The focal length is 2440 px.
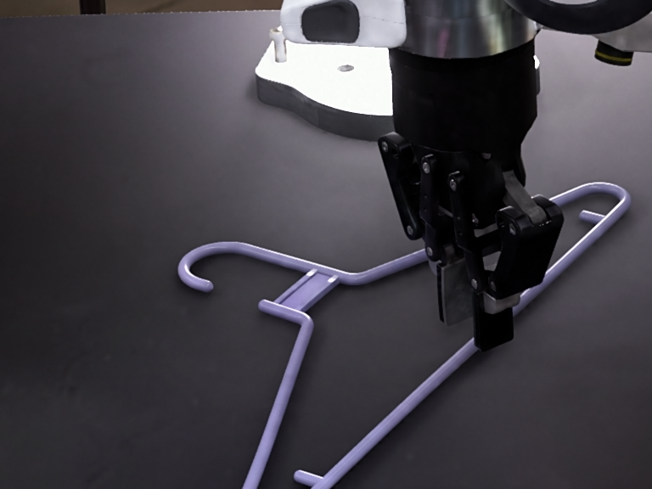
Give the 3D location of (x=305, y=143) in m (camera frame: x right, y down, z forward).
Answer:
(-0.014, -0.066, 1.583)

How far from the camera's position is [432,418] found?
1.302m

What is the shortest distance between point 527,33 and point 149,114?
18.49 inches

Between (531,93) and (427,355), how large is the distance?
0.602 ft

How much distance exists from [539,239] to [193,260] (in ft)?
0.927

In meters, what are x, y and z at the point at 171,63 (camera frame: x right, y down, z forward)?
(-0.108, -0.126, 1.696)

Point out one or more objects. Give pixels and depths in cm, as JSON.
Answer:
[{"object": "purple hanger", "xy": [289, 306], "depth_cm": 140.0}]

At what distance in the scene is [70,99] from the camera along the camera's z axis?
165.4 cm

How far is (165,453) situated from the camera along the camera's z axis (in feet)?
4.216

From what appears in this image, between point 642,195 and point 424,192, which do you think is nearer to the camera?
point 424,192

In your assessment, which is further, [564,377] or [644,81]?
[644,81]

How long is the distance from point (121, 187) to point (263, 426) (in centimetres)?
29.1

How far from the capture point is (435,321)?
1.386 meters

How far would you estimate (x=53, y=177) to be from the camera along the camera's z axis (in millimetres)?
1559

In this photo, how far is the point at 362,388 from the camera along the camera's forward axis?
133.0cm

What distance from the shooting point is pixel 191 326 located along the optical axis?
1.394m

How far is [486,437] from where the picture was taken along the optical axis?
128.3 centimetres

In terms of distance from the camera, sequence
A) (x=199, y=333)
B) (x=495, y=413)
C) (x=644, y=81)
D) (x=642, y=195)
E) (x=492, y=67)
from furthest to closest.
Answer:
(x=644, y=81), (x=642, y=195), (x=199, y=333), (x=495, y=413), (x=492, y=67)
